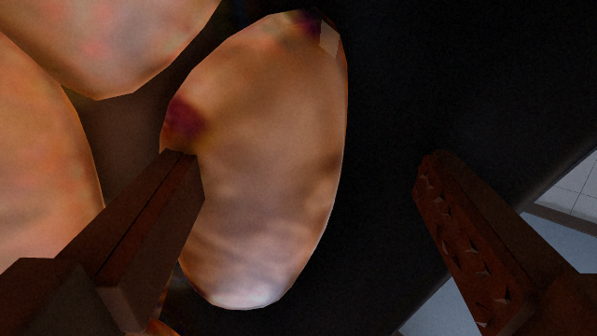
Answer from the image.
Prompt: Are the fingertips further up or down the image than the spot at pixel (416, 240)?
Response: In the image, the fingertips appear further up.

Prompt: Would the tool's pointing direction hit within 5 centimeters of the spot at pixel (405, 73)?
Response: Yes

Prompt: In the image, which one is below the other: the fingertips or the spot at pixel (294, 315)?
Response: In the image, the spot at pixel (294, 315) is below the fingertips.

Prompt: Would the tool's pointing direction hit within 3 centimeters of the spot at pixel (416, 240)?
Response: No

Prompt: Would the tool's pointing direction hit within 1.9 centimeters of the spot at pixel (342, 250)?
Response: No

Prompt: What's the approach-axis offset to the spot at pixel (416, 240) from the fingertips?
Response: Still 0.5 centimeters.

